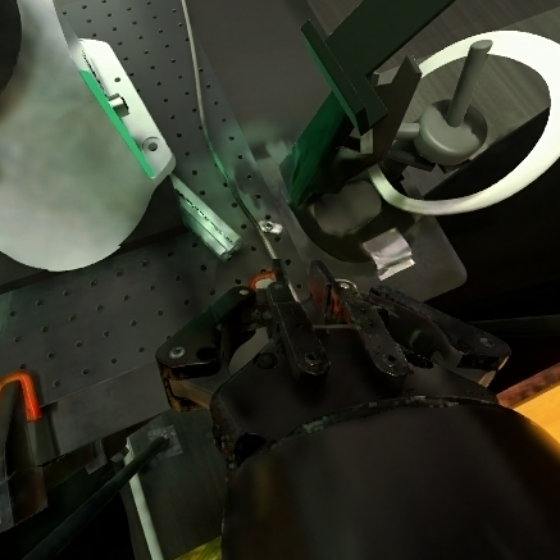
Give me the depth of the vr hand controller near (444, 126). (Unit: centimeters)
17.5 cm
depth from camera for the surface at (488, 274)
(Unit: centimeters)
68.3 cm
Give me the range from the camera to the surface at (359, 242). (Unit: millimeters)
247 mm
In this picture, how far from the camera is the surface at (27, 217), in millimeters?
132 mm
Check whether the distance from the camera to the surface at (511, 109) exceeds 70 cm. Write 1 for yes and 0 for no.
1
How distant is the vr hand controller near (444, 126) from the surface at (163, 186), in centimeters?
21.4 cm
